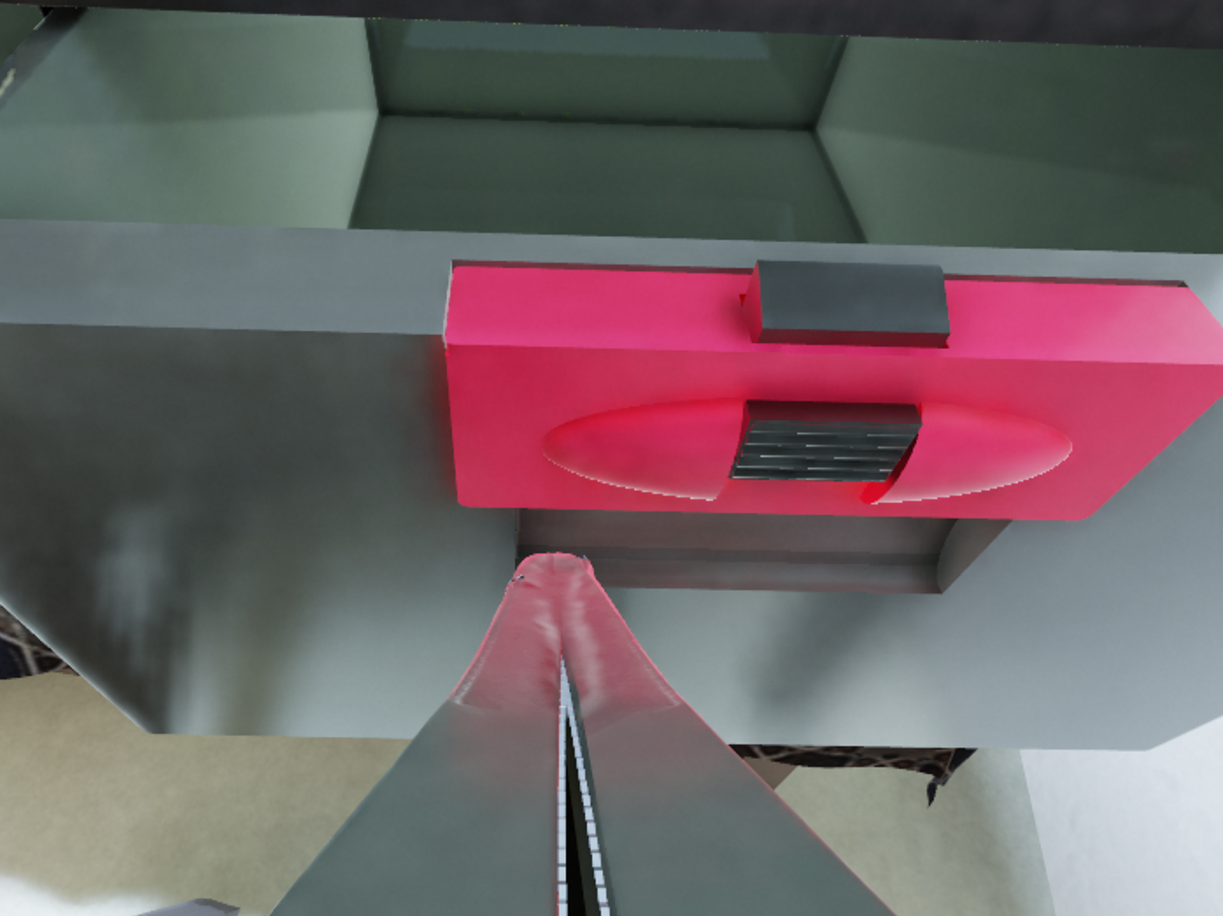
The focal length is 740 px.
Estimate how far from the lens the pinkish-red rectangular block near (612, 429) is. Reply in plain English. Answer: Relative to the camera, the pinkish-red rectangular block near (612, 429) sits at a depth of 100 mm.
Let me know the length of the pinkish-red rectangular block near (612, 429). Reply in plain English. Answer: Measured end to end, the pinkish-red rectangular block near (612, 429) is approximately 100 mm.
